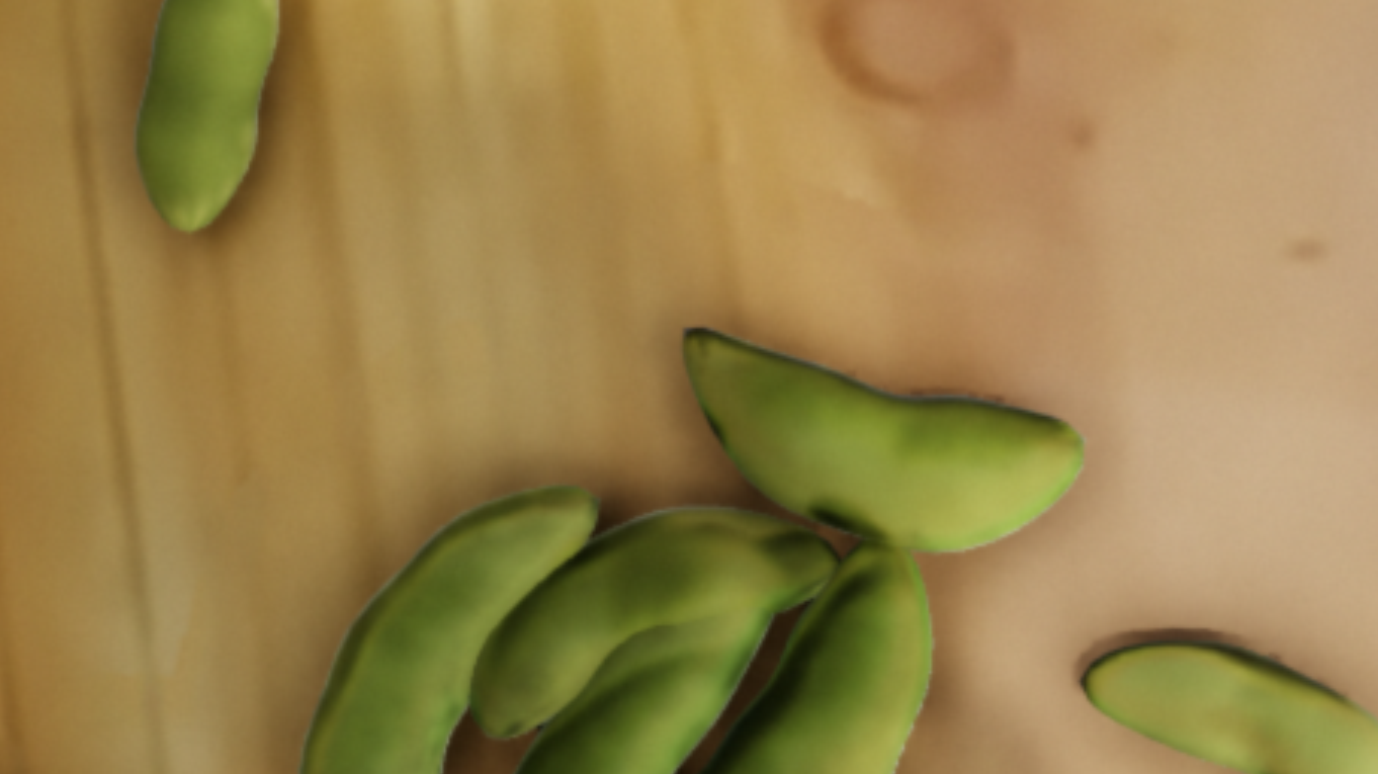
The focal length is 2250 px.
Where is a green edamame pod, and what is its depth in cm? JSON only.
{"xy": [220, 129], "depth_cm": 23.4}
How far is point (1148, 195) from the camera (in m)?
0.226
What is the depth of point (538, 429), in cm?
23.4
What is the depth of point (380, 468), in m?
0.236
